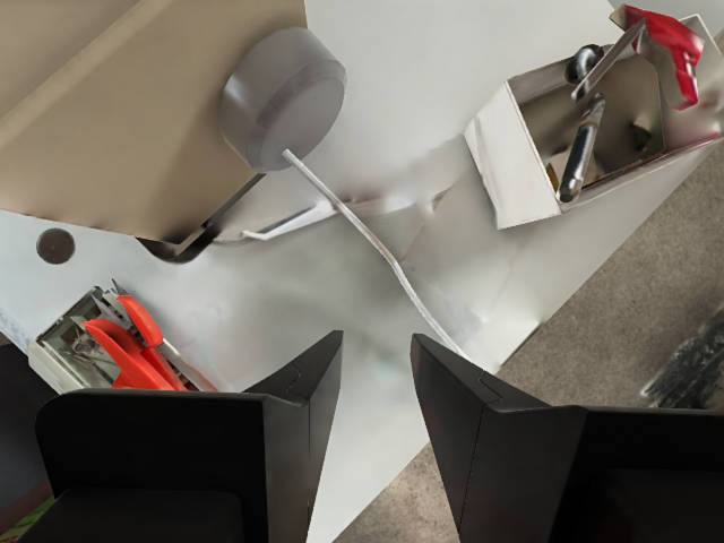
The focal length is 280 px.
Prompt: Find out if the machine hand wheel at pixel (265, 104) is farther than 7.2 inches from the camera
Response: No.

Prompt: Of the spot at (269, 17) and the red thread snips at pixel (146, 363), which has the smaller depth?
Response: The spot at (269, 17).

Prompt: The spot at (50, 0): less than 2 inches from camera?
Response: No.

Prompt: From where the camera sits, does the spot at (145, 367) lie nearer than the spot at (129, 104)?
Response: No.

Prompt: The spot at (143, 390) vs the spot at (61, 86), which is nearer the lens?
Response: The spot at (143, 390).

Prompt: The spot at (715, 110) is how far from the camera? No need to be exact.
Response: 7 inches.

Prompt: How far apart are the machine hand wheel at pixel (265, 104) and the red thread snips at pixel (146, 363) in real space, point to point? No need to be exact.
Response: 7 inches.

